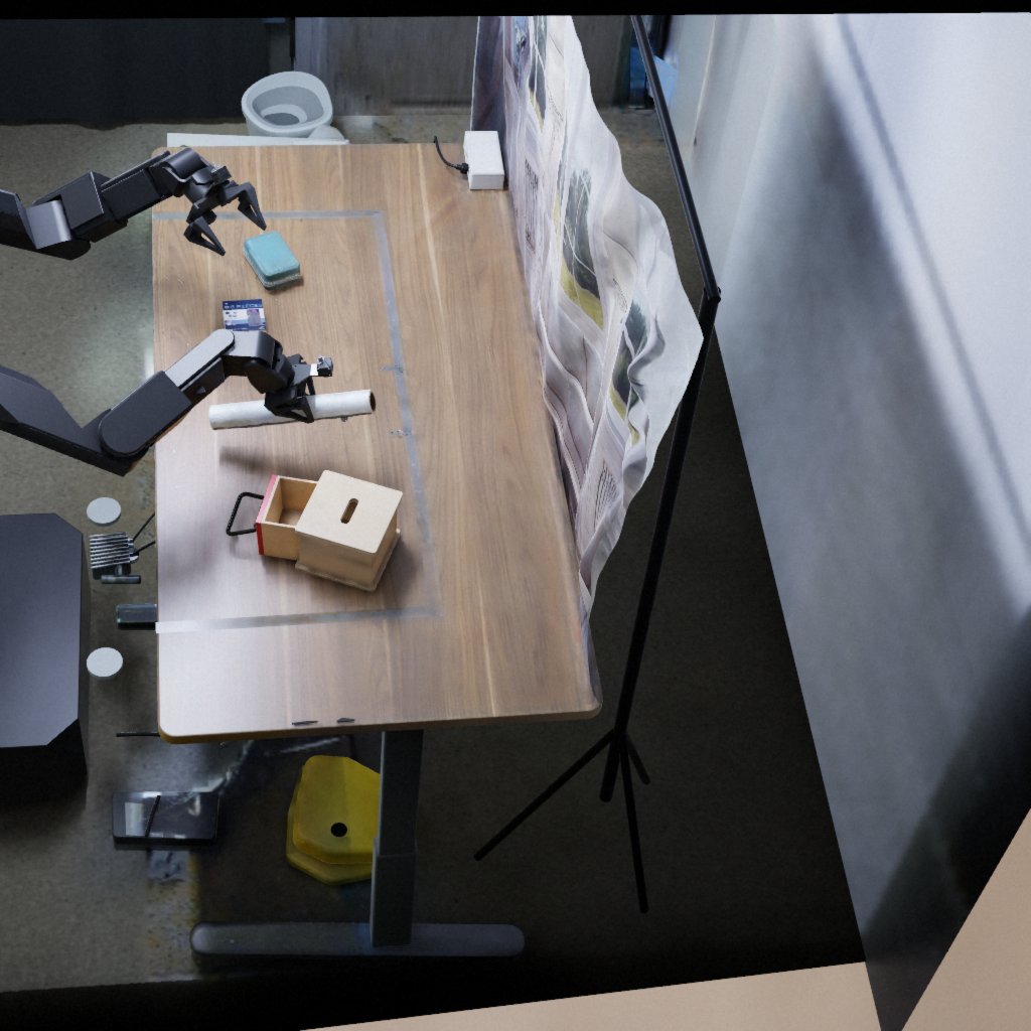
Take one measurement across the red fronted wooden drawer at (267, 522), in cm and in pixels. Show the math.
Physical span ≈ 14.4 cm
Edge pixels: (260, 554), (279, 475)
Apparent span = sqrt((279 - 260)^2 + (554 - 475)^2) = 81 px
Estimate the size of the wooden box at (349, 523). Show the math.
Physical span ≈ 18.5 cm
Edge pixels: (333, 580), (362, 480)
Apparent span = sqrt((362 - 333)^2 + (580 - 480)^2) = 104 px
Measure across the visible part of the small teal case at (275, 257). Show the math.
Physical span ≈ 8.6 cm
Edge pixels: (253, 272), (289, 248)
Apparent span = sqrt((289 - 253)^2 + (272 - 248)^2) = 43 px
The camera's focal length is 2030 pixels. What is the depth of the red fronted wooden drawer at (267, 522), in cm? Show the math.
Depth = focal length * physical span / apparent span = 2030 * 14.4 / 81 = 360.9 cm
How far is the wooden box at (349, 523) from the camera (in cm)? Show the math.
Depth = focal length * physical span / apparent span = 2030 * 18.5 / 104 = 361.1 cm
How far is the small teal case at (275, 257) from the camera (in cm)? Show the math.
Depth = focal length * physical span / apparent span = 2030 * 8.6 / 43 = 406.0 cm
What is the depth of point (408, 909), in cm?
395.0
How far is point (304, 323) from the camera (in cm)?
398.0
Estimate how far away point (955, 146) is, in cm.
361.3
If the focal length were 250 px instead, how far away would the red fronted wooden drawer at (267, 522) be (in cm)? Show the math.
Depth = focal length * physical span / apparent span = 250 * 14.4 / 81 = 44.4 cm
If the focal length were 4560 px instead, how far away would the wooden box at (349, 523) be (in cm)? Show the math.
Depth = focal length * physical span / apparent span = 4560 * 18.5 / 104 = 811.2 cm
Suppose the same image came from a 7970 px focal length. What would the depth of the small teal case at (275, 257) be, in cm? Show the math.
Depth = focal length * physical span / apparent span = 7970 * 8.6 / 43 = 1594.0 cm
